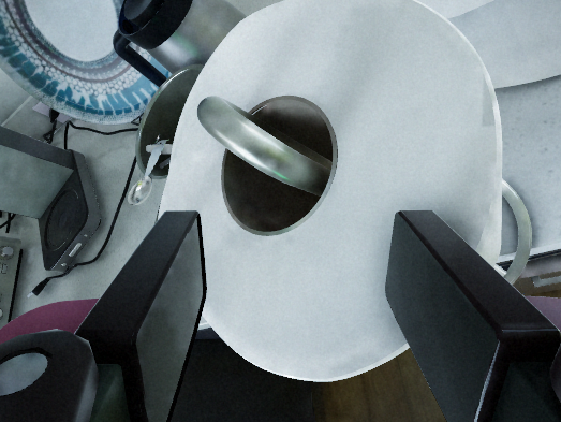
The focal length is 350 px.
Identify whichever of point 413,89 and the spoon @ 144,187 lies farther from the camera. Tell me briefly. The spoon @ 144,187 lies farther out.
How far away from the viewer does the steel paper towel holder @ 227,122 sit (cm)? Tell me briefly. Close to 8.4 cm.
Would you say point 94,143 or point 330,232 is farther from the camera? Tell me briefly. Point 94,143.
